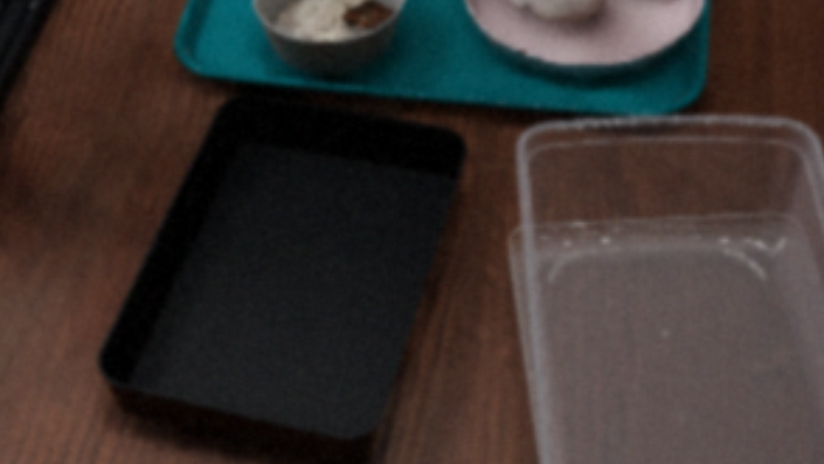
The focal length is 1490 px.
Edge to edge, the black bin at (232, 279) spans 18.6 centimeters.
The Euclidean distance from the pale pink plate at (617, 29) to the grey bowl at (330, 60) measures 22.8 centimeters.
